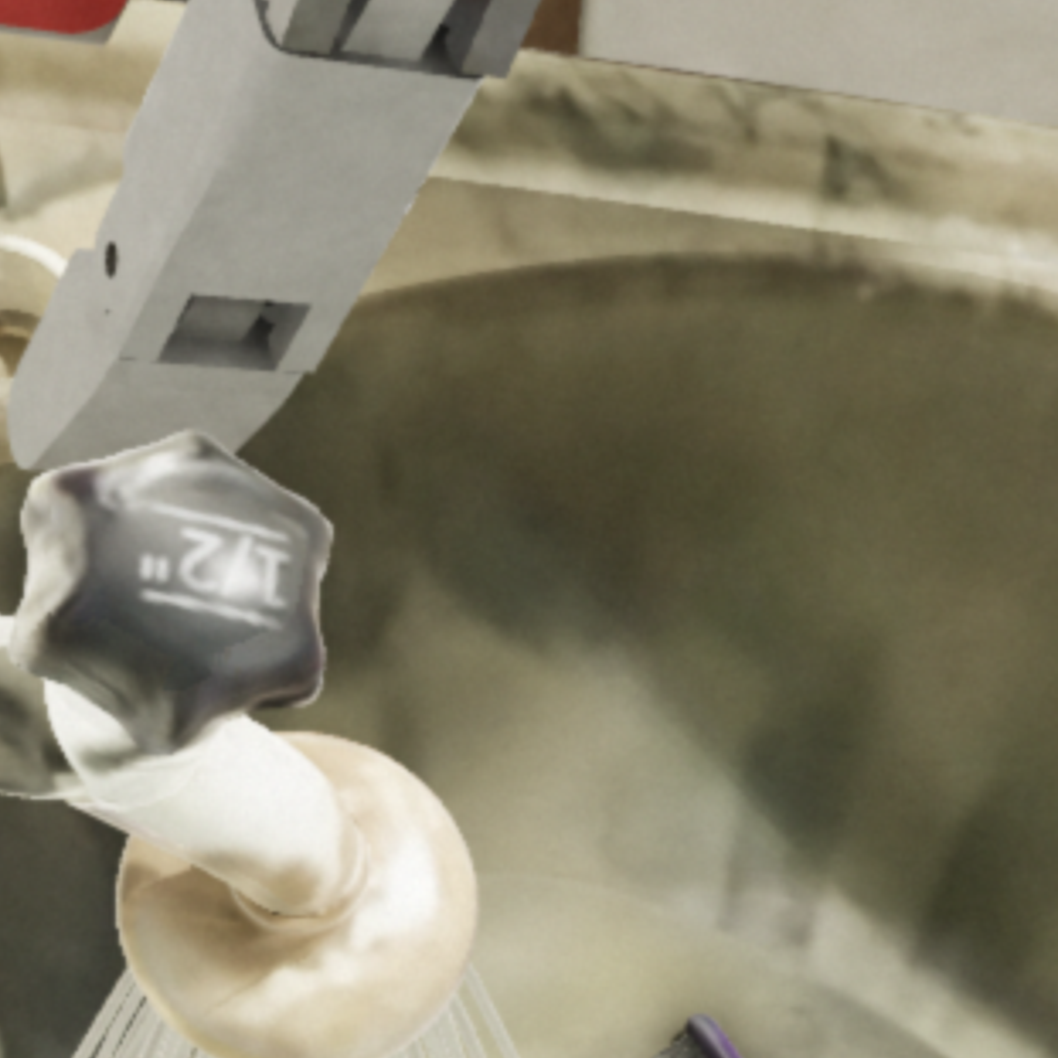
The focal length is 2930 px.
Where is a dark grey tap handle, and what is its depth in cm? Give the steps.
Position in the image: (222, 614)
Endpoints: (160, 754), (179, 432)
Size in pixels = √((179 - 160)² + (754 - 432)²) = 323 px
Real size ≈ 3.2 cm
Distance = focal length × real size / size in pixels = 2930 × 3.2 / 323 = 29.0 cm
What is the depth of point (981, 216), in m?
0.61
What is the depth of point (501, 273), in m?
0.61
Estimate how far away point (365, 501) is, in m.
0.65
